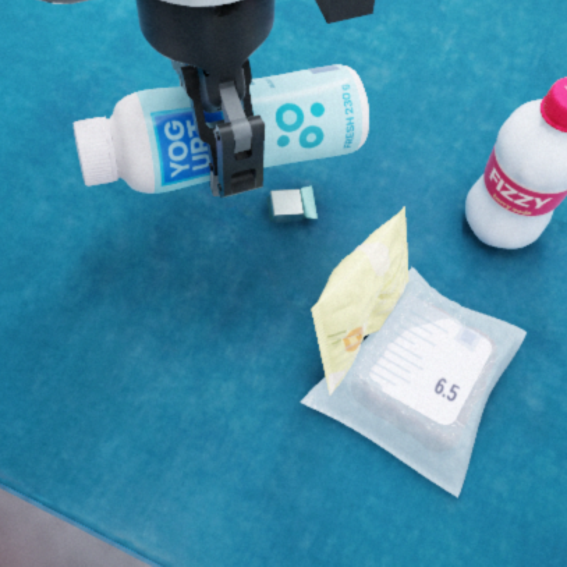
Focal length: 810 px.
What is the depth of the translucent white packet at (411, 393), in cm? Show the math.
Actual size: about 10.9 cm
Endpoints: (380, 446), (465, 307)
Apparent size = sqrt((465 - 380)^2 + (446 - 307)^2) = 163 px
Distance = focal length * actual size / apparent size = 810 * 10.9 / 163 = 54.2 cm
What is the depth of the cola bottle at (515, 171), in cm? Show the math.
Actual size: about 5.6 cm
Endpoints: (489, 158), (565, 197)
Apparent size = sqrt((565 - 489)^2 + (197 - 158)^2) = 85 px
Distance = focal length * actual size / apparent size = 810 * 5.6 / 85 = 53.4 cm
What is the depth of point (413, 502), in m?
0.513
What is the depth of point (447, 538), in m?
0.502
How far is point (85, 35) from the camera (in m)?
0.708
